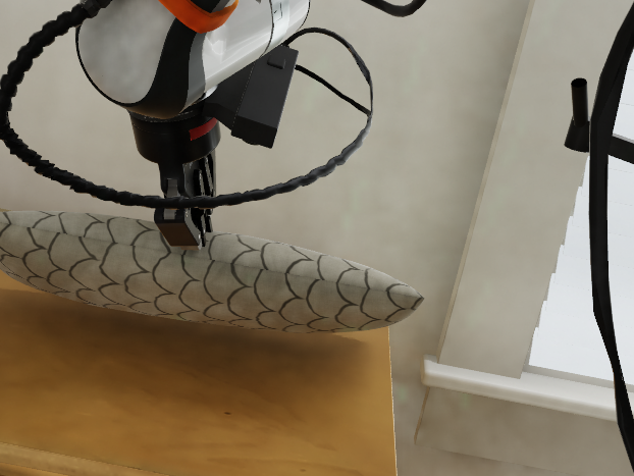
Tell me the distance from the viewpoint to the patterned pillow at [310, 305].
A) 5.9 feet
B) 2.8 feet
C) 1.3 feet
B) 2.8 feet
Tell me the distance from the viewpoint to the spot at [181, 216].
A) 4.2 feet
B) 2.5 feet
B) 2.5 feet
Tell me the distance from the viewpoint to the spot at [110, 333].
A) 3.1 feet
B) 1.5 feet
A) 3.1 feet
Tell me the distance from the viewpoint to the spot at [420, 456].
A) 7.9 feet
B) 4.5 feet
B) 4.5 feet
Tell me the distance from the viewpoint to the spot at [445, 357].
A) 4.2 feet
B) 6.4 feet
A) 4.2 feet
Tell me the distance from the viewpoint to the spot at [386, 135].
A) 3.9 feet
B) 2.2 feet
A) 3.9 feet
